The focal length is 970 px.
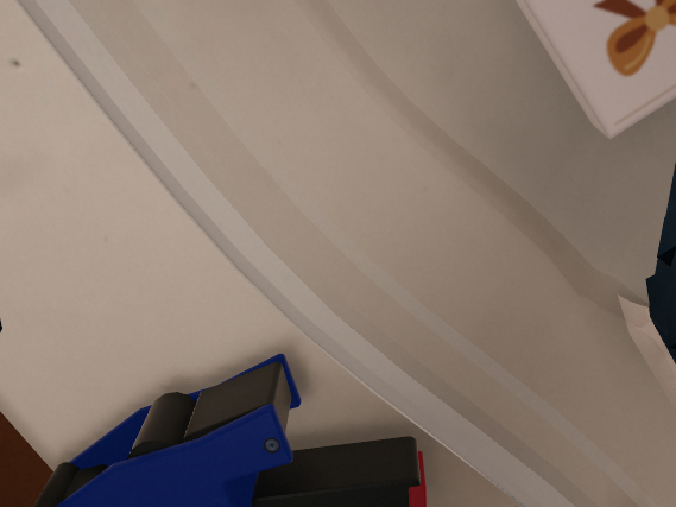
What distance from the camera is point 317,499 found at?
0.285 meters

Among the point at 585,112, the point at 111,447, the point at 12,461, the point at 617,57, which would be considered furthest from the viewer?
the point at 12,461

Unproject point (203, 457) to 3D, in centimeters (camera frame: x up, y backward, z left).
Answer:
(-5.8, -27.5, 3.8)

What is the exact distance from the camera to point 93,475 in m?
0.309

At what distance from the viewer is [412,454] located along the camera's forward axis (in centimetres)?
29.6

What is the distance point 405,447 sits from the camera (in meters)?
0.300

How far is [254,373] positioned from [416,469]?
57 mm

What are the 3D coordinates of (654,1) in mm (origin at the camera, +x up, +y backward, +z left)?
(64, -248, -80)

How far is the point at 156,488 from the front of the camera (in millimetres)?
279

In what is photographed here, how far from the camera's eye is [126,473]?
0.911ft

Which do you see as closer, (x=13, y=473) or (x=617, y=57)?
(x=617, y=57)

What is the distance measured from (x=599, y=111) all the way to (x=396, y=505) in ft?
0.414

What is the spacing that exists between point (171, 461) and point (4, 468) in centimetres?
66.4

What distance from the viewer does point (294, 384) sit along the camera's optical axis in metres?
0.307

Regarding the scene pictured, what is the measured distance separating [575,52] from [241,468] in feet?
0.479

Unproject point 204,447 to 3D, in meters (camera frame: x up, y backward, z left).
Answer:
(-0.055, -0.274, 0.038)

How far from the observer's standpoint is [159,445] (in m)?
0.279

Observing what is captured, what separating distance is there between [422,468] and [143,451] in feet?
0.273

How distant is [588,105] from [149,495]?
164 millimetres

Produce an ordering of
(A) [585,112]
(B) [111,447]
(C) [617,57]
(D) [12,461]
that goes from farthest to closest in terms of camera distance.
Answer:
(D) [12,461]
(B) [111,447]
(A) [585,112]
(C) [617,57]

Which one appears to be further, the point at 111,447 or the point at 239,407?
the point at 111,447

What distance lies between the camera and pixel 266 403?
0.903 feet

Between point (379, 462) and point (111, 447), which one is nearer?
point (379, 462)
